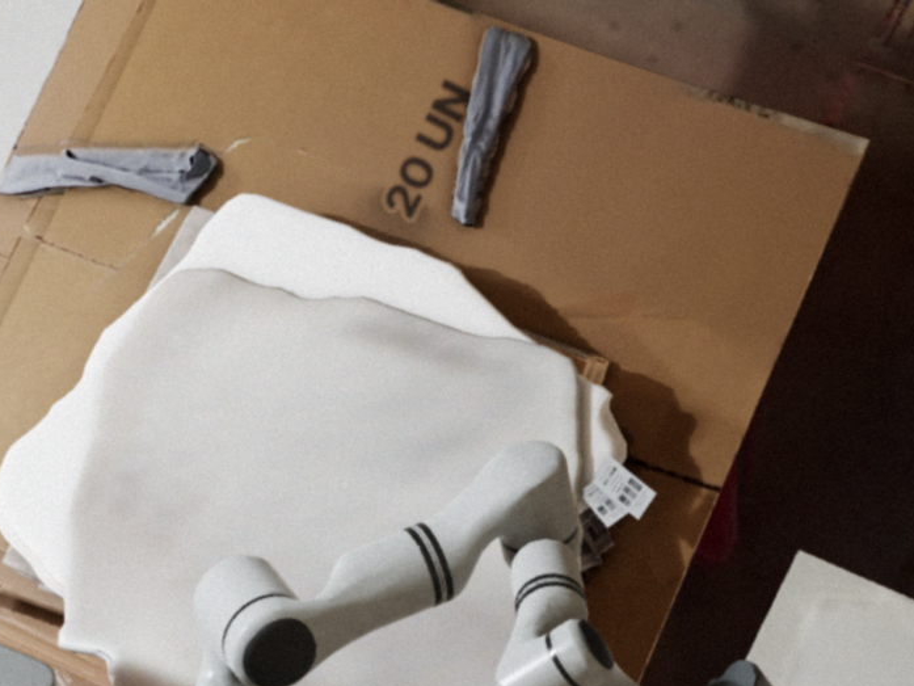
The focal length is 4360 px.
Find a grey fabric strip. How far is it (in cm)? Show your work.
Pixel: (180, 176)
Opposite edges: (1, 174), (212, 174)
Size in the image = 212 - 1 = 211 px
Actual size ~ 20.7 cm
Depth = focal length * actual size / size in the image = 4360 * 20.7 / 211 = 427.7 cm
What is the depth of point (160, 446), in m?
4.062
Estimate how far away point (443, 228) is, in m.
4.232
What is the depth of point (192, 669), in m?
3.966
